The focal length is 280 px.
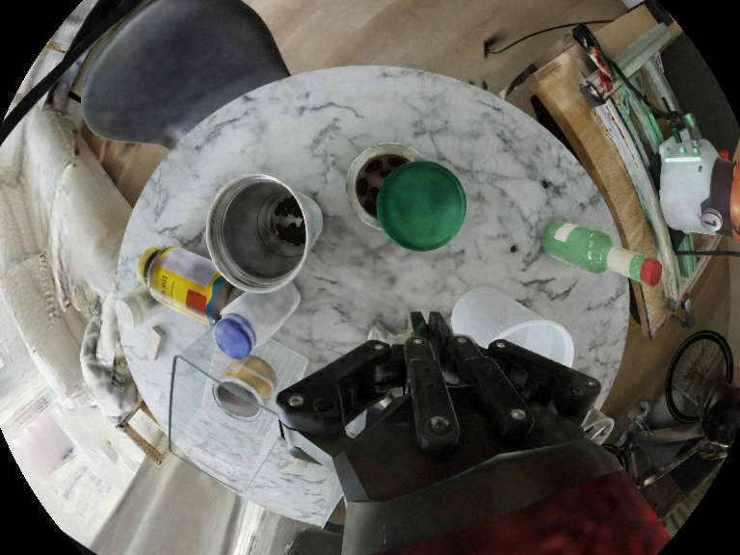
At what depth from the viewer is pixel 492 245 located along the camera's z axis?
0.320m

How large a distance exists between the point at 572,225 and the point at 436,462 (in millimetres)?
319

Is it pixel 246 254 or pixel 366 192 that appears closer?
pixel 246 254

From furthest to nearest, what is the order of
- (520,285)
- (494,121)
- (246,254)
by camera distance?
(520,285), (494,121), (246,254)

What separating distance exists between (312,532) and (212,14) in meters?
2.119

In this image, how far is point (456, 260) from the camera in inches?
12.89

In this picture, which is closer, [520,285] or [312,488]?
[520,285]

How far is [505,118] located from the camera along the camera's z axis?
272mm

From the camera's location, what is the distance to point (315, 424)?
0.075 metres

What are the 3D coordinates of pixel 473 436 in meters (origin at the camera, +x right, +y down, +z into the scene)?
(0.031, 0.047, 0.068)

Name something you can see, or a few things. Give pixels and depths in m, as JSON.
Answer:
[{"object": "green bottle", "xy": [572, 248], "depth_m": 0.245}, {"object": "gray cup", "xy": [243, 253], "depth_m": 0.248}, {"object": "green lid", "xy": [427, 208], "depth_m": 0.246}]

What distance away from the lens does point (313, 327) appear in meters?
0.362

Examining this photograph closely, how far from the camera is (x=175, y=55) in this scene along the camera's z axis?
298mm

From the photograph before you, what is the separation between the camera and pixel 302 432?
0.253 feet

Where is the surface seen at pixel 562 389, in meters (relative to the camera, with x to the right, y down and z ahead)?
(0.074, 0.043, 0.081)

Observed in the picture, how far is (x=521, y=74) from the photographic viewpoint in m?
0.392

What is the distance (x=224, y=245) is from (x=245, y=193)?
51 mm

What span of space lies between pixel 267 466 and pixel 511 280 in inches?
23.48
